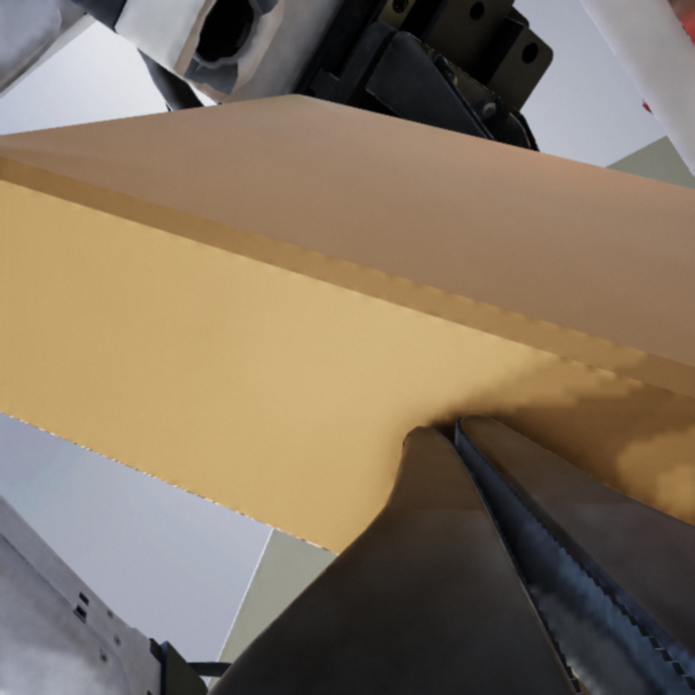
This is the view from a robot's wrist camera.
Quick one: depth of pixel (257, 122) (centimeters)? 16.8 centimeters
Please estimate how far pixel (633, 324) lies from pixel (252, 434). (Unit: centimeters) 5.2 centimeters
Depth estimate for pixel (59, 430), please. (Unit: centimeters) 12.4 centimeters
